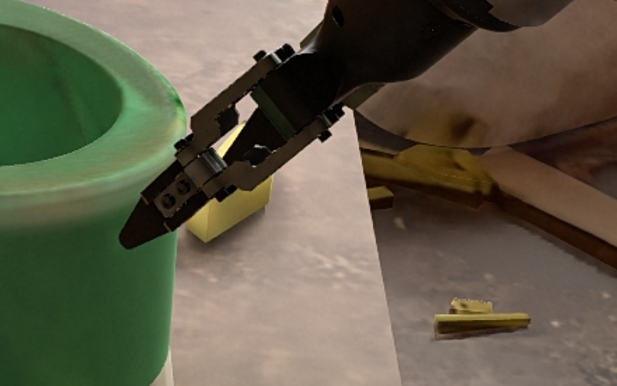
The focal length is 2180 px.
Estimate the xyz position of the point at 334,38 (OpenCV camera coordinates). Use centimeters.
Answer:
(1.0, -5.9, 82.7)

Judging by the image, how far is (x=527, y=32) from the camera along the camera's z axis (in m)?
2.78

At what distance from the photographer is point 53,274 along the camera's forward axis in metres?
1.02

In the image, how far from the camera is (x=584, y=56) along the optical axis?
2841mm

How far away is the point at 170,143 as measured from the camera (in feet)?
3.46

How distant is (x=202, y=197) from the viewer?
0.85 metres

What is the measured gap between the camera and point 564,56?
2816 mm

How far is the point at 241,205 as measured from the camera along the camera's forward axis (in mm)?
1315

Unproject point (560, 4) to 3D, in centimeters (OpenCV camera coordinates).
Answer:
(9.2, -6.9, 79.6)

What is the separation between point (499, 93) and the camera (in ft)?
9.12

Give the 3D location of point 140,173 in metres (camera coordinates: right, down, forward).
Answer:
(-0.079, -0.009, 1.030)

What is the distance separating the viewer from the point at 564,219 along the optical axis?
2.79 meters

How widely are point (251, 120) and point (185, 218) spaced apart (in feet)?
0.32
